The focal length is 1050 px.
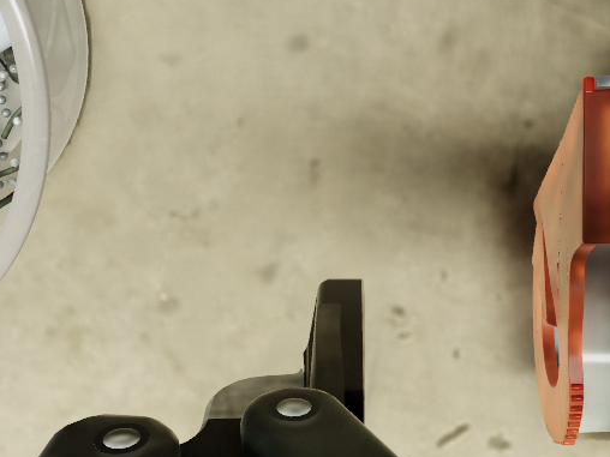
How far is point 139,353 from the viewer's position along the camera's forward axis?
279 millimetres

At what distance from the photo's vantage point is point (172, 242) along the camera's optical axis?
266 mm

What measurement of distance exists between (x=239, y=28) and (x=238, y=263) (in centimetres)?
6.0

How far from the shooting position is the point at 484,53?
0.803 ft

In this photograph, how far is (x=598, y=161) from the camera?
19.8 centimetres

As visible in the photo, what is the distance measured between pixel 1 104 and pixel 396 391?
12.4 centimetres

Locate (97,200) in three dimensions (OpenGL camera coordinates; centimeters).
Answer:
(-5.2, 0.7, -26.3)

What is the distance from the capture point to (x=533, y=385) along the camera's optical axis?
10.93 inches

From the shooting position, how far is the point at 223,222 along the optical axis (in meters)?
0.264

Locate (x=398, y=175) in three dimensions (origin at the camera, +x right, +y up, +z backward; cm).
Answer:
(2.3, 1.3, -25.7)

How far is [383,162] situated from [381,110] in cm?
1.3

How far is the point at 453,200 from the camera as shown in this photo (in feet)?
0.850

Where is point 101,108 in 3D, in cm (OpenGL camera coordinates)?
(-4.9, 2.9, -25.4)

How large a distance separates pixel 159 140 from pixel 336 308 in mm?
122

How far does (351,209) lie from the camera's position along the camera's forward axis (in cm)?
26.1

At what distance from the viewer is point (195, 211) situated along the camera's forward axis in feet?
0.863

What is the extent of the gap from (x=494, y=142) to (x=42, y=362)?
0.131 meters
